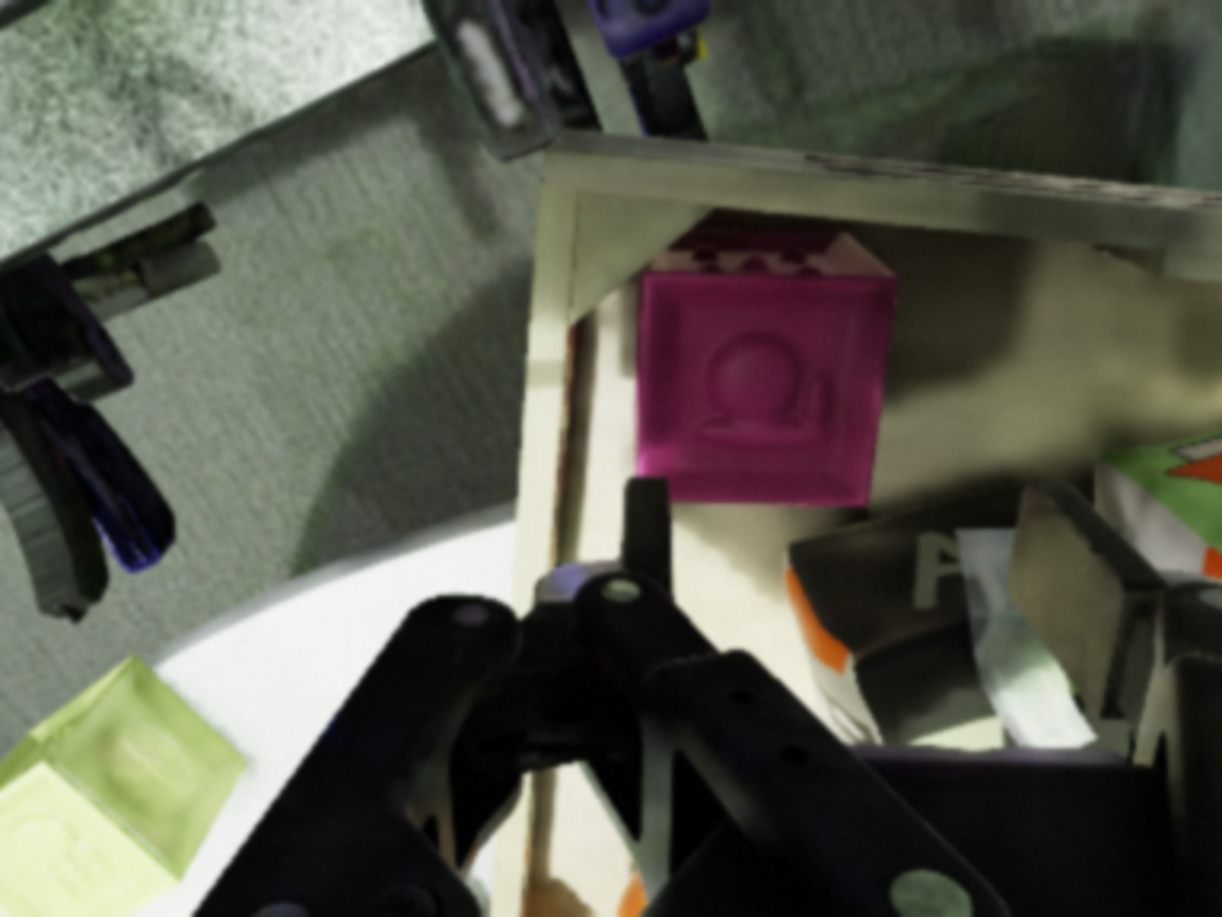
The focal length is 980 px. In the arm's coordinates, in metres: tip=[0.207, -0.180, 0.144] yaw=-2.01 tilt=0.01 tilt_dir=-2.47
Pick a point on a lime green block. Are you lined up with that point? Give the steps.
Lime green block: at (116, 838)
Where the gripper would land: (786, 412)
Gap right in the picture ≈ -0.183 m
Gap up in the picture ≈ -0.135 m
Picture right, in the arm's axes = (cos(yaw), sin(yaw)) = (cos(-2.01), sin(-2.01)) = (-0.425, -0.905)
Picture up, in the arm's axes = (-sin(yaw), cos(yaw)) = (0.905, -0.425)
Move = gap right * picture right + gap up * picture up = -0.183 * (-0.425, -0.905) + (-0.135) * (0.905, -0.425) = (-0.044, 0.223) m
Target = tip + move = (0.207, -0.180) + (-0.044, 0.223) = (0.163, 0.043) m
Distance to move = sqrt((-0.044)^2 + 0.223^2) = 0.227 m
Lined up (within 0.02 m)? 0.227 >= 0.02, so no
